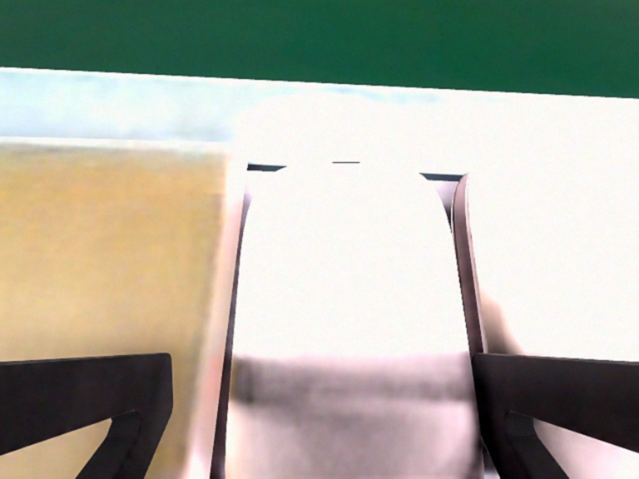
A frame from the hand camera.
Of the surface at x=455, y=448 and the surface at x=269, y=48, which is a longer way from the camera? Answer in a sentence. The surface at x=269, y=48 is the farther one.
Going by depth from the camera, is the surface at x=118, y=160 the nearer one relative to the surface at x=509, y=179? no
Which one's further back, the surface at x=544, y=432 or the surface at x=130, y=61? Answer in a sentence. That's the surface at x=130, y=61.
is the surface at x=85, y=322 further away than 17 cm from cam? no
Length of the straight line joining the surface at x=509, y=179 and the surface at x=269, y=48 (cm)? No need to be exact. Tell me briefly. Straight line: 13 cm.
